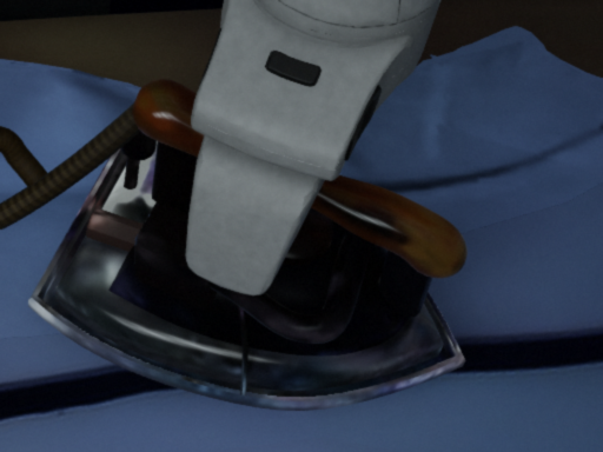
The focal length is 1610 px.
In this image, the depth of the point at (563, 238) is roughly 0.97 m.
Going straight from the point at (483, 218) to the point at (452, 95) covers 0.10 m.
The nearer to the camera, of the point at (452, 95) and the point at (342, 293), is the point at (342, 293).
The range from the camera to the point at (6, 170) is 0.92 m.
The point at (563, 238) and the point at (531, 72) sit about 0.13 m from each other.
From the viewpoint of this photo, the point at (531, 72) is 1.05 m away.
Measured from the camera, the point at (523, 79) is 1.04 m away.
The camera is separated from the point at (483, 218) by 0.97 m.
